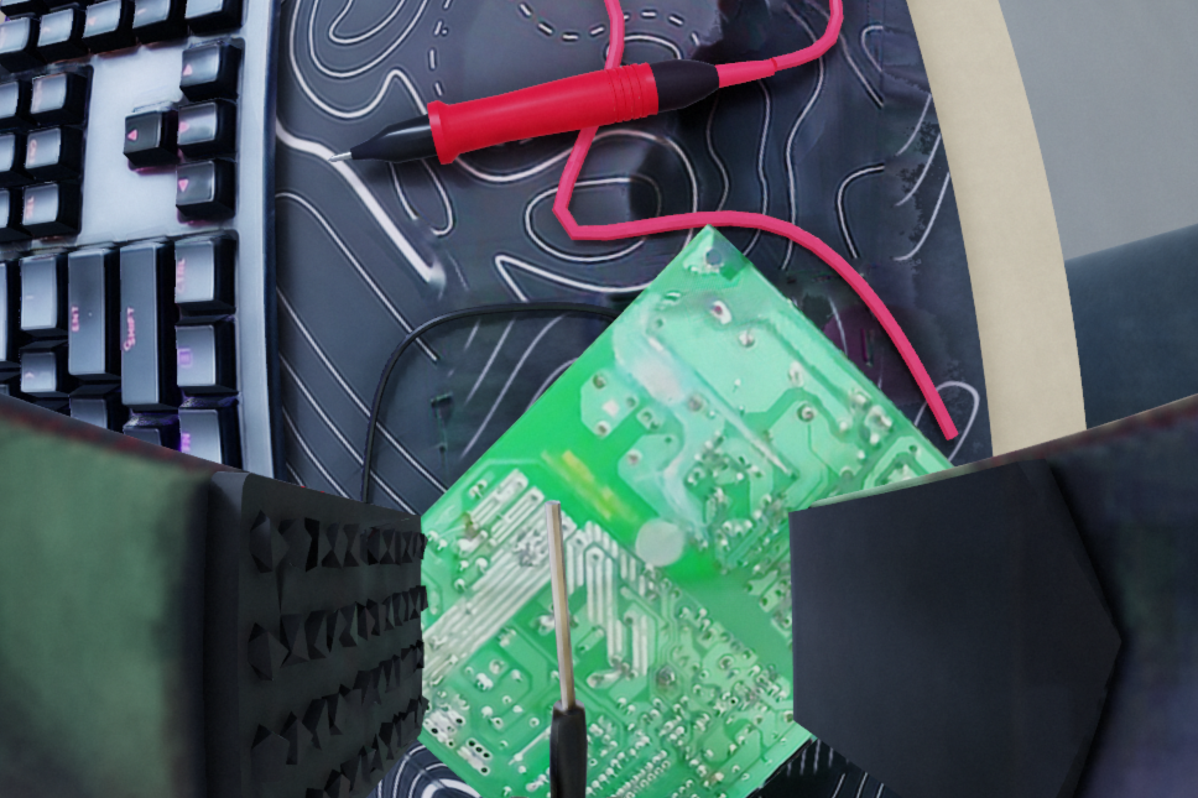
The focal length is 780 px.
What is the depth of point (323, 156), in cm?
23.6
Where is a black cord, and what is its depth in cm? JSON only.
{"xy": [366, 462], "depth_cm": 22.2}
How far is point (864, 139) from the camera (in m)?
0.238
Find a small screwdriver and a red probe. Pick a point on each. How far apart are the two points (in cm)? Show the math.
Small screwdriver: at (572, 731), depth ~ 10.4 cm
Red probe: at (629, 83), depth ~ 22.2 cm
Offset across the image ~ 13.0 cm
Depth offset = 22.2 - 10.4 = 11.8 cm
Straight-line distance = sqrt(offset across the image**2 + depth offset**2) = sqrt(13.0**2 + 11.8**2) = 17.6 cm
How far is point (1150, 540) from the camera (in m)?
0.028
